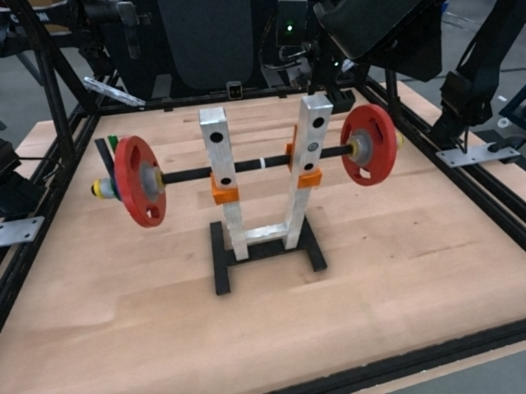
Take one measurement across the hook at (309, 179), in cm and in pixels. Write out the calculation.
Actual size: about 2.9 cm
Edge pixels: (297, 187), (321, 173)
Size in pixels = sqrt((321 - 297)^2 + (187 - 173)^2) = 28 px
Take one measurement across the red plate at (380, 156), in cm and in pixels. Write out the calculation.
Actual size: about 9.2 cm
Edge pixels: (368, 103), (368, 185)
Size in pixels = 185 - 103 = 82 px
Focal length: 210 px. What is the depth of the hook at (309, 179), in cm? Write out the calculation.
Depth = focal length * actual size / size in pixels = 210 * 2.9 / 28 = 21.8 cm
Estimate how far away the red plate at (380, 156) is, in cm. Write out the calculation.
Depth = focal length * actual size / size in pixels = 210 * 9.2 / 82 = 23.6 cm
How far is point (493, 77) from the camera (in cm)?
38.5
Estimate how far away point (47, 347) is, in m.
0.293
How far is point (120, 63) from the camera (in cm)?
161.4
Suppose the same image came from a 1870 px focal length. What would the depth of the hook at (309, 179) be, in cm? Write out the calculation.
Depth = focal length * actual size / size in pixels = 1870 * 2.9 / 28 = 193.7 cm
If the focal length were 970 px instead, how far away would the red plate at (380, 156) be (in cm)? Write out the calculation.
Depth = focal length * actual size / size in pixels = 970 * 9.2 / 82 = 108.8 cm
